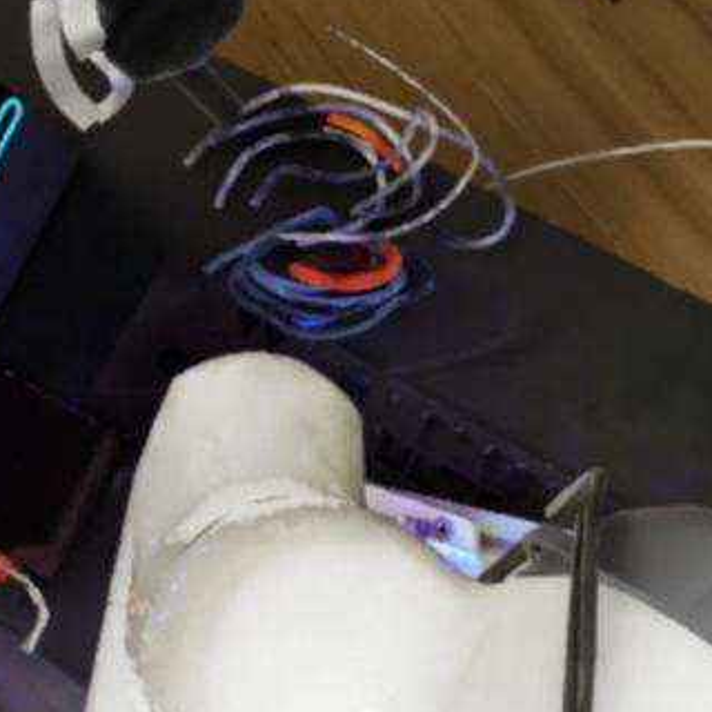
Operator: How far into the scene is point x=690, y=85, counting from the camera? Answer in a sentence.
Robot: Point x=690, y=85 sits about 1.92m away.
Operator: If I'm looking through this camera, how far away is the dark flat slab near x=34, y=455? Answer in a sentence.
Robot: It's about 1.24m away.
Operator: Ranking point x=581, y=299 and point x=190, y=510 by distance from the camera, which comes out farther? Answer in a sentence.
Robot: Point x=581, y=299 lies farther out.
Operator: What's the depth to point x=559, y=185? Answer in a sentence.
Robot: That's 1.95m.
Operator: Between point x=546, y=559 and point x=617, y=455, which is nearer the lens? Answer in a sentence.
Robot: That would be point x=546, y=559.
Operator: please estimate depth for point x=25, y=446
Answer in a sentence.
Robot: It's 1.24m away.
